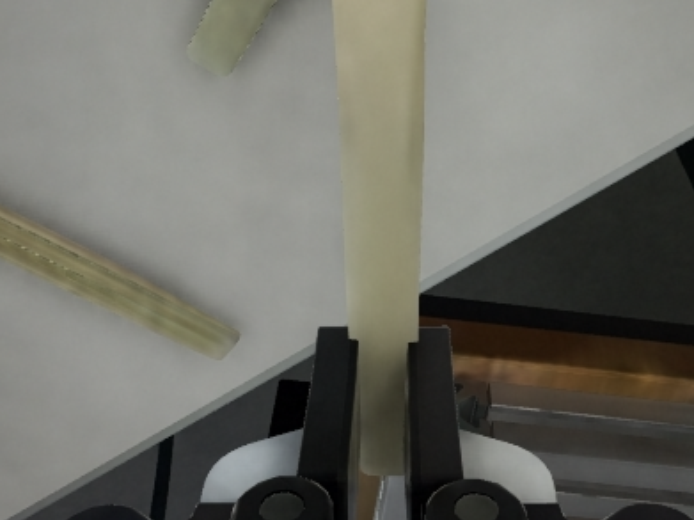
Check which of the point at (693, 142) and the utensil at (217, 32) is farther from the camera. the point at (693, 142)
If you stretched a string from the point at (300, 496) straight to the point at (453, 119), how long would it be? 104 millimeters
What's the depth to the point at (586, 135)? 186 millimeters
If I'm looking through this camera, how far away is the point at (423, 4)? 106 millimeters
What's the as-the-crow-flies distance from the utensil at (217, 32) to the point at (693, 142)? 539 millimeters
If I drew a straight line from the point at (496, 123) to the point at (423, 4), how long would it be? 83 millimeters
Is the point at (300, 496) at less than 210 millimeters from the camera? yep
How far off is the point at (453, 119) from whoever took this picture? 186 millimeters
